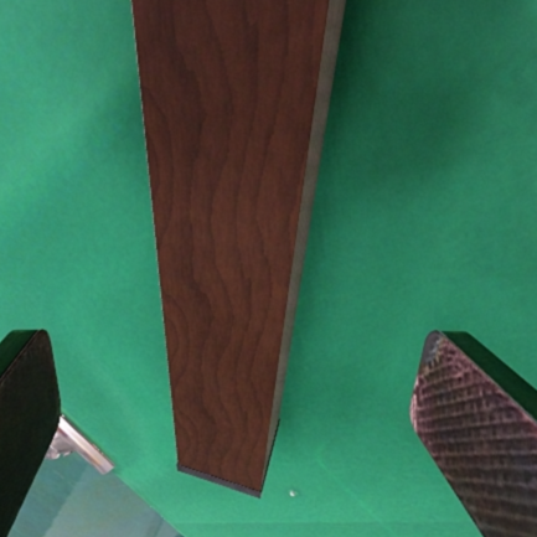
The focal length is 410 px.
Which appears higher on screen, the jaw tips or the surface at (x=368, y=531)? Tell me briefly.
The jaw tips are higher in the 2D image.
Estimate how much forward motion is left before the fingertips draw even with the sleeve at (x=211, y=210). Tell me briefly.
39 mm along the approach axis.
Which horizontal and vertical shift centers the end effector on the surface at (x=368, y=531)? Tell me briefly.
Slide 96 mm right and 197 mm down.
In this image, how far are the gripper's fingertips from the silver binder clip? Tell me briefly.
283 mm.
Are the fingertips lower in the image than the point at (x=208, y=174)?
Yes.
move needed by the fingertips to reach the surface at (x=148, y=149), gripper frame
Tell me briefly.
About 22 mm left, 38 mm up and 40 mm forward.
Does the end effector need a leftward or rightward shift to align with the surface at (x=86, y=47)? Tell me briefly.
The surface at (x=86, y=47)? left.
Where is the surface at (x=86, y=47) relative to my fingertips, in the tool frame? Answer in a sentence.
The gripper should go 48 mm left, 68 mm up and 88 mm forward.
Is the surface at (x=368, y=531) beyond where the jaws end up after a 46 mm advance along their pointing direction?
Yes
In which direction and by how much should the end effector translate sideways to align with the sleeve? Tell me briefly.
It's 5 mm left.
